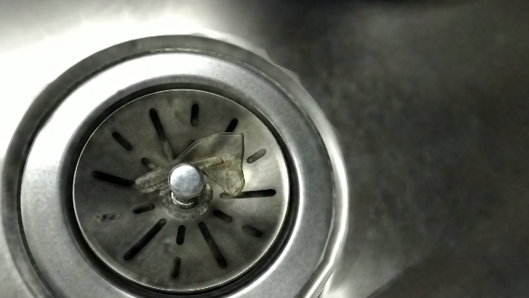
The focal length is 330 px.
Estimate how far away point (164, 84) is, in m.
0.138
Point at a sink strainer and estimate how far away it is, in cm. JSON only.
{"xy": [206, 156], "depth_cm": 14.6}
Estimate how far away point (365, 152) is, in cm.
13.7
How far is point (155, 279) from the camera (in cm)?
11.8
